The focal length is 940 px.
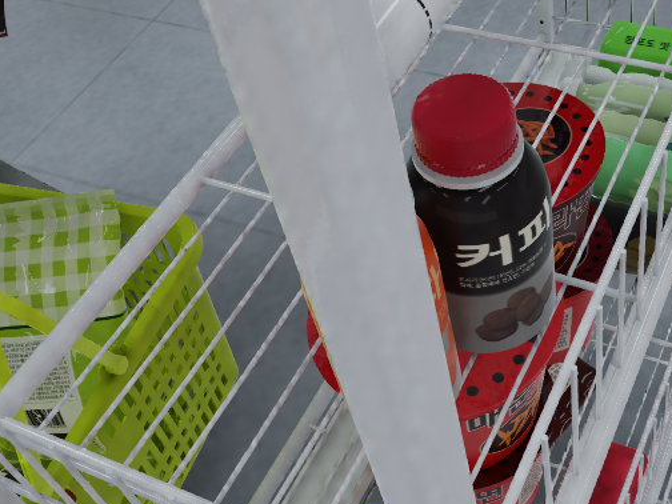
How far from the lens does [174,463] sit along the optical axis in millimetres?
741

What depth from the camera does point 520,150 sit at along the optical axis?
0.35 m

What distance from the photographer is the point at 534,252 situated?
36.7 centimetres

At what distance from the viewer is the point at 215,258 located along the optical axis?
1.37 metres

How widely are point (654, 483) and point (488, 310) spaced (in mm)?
318

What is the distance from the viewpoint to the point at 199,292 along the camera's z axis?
1.554 feet

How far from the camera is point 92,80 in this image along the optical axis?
5.608 feet

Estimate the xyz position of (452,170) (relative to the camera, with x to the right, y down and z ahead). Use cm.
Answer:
(4.2, -3.0, 34.0)

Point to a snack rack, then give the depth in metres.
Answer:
(327, 148), 0.116 metres

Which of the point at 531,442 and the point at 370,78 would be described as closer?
the point at 370,78

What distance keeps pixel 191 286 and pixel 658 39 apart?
0.50 meters

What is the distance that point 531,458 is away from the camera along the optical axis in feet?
0.96

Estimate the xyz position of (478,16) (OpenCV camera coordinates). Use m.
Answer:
(0.247, -0.410, 1.619)

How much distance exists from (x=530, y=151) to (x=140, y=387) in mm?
456

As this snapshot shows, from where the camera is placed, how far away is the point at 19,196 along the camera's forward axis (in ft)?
2.48

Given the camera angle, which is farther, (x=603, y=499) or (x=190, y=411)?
(x=603, y=499)

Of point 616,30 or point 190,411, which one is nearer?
point 190,411

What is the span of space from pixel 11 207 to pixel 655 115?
0.54 meters
